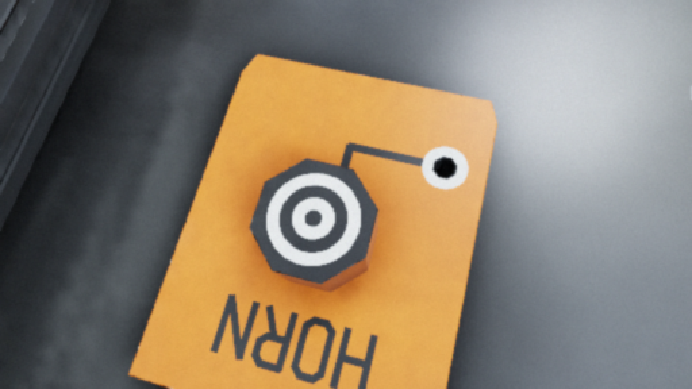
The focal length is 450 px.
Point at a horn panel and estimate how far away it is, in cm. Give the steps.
Position in the image: (330, 161)
Endpoints: (188, 216), (468, 272)
Size in pixels = sqrt((468 - 188)**2 + (272 - 216)**2) = 286 px
Real size ~ 8.0 cm
Distance = focal length * real size / size in pixels = 450 * 8.0 / 286 = 12.6 cm
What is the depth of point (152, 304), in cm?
13.2
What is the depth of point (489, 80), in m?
0.146
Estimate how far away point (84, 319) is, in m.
0.132
